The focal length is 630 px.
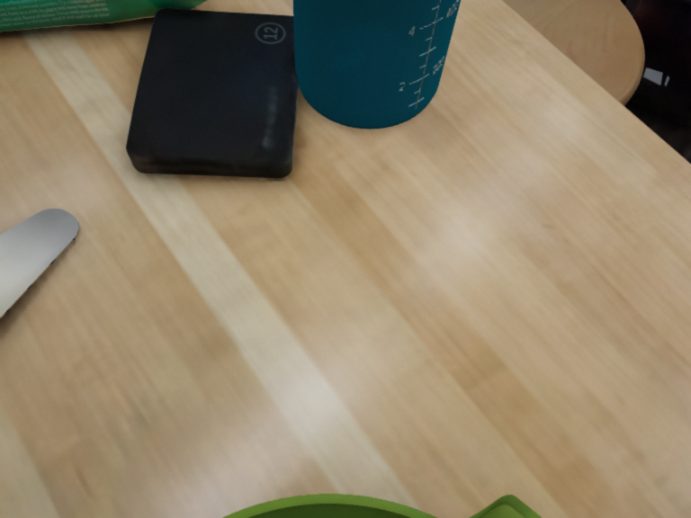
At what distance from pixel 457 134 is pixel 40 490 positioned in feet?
0.97

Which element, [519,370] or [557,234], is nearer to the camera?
[519,370]

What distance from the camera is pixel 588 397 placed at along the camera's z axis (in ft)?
1.04

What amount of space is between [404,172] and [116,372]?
194 millimetres

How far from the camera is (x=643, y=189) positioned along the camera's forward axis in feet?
1.24

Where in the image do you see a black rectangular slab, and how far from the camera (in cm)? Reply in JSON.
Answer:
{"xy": [205, 84], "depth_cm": 37.6}

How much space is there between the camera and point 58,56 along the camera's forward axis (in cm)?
40.5

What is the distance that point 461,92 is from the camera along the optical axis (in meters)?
0.41

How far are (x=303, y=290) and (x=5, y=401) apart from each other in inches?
6.06

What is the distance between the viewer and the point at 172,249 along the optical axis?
1.135 ft

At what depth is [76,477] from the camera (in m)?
0.29

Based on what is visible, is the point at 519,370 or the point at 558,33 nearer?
the point at 519,370

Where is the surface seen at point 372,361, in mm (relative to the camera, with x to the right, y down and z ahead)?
(13, 52, 322)

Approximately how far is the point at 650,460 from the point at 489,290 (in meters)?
0.11

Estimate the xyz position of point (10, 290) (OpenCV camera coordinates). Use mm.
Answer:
(-170, 16, 321)

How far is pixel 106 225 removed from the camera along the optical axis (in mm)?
351

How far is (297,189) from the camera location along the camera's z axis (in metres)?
0.37

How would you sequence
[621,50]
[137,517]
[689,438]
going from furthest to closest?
[621,50] → [689,438] → [137,517]
